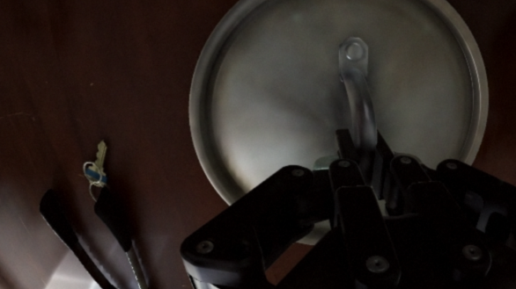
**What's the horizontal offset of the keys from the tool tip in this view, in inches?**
left: 8.5in

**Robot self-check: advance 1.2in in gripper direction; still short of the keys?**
yes

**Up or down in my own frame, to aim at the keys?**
down

